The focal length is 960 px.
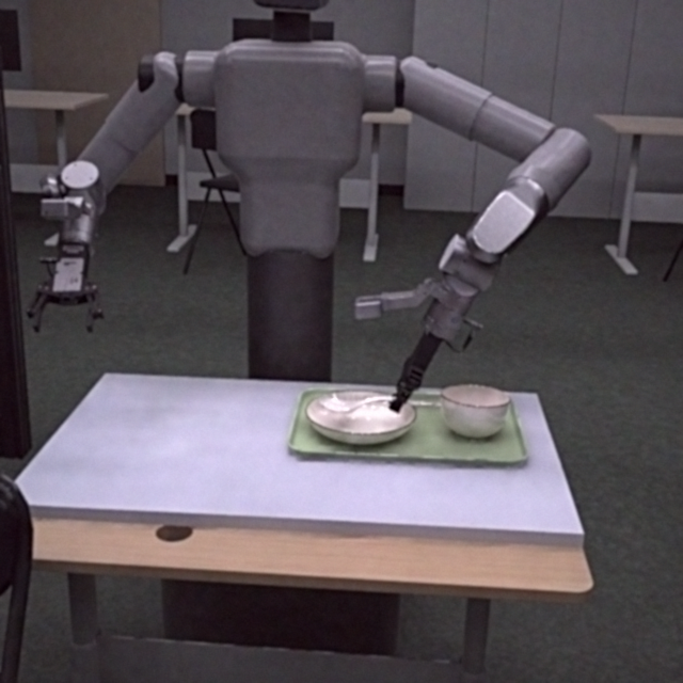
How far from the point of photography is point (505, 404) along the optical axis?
1.52m

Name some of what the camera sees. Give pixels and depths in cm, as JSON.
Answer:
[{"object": "cream bowl", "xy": [463, 412], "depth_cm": 150.7}, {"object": "white soup spoon", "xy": [347, 406], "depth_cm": 157.5}]

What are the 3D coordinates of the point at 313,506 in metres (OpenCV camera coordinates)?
(-0.039, 0.229, 1.336)

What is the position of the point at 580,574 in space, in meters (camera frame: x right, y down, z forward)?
(0.304, 0.297, 1.228)

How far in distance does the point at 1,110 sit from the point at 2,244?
13.92 inches

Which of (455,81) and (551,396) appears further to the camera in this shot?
(551,396)

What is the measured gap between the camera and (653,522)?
102.14 inches

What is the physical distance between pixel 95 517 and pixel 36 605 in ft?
3.15

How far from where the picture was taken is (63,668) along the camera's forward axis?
1.95m

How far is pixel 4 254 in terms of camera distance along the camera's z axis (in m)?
2.61

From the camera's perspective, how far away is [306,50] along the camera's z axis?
165.8 centimetres

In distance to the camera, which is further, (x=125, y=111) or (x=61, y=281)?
(x=125, y=111)

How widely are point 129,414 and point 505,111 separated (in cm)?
82.1

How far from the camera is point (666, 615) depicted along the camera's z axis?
2197mm

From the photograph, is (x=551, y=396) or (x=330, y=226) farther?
(x=551, y=396)

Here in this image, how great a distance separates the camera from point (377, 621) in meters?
1.86

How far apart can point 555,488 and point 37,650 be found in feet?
3.92

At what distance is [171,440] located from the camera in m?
1.53
